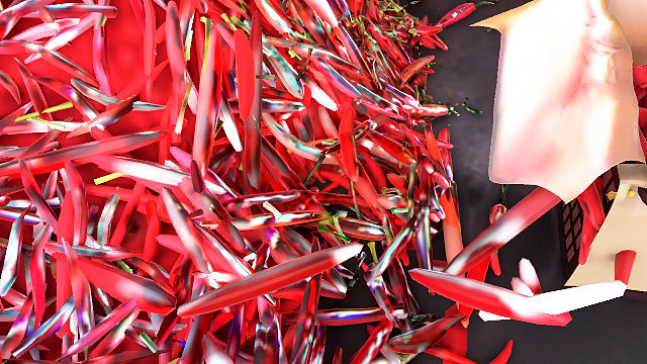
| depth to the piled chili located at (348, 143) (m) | 0.650 |
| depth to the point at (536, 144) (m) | 0.503 |
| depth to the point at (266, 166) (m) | 0.670 |
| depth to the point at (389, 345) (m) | 0.522 |
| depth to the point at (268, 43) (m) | 0.637 |
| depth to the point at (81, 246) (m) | 0.536 |
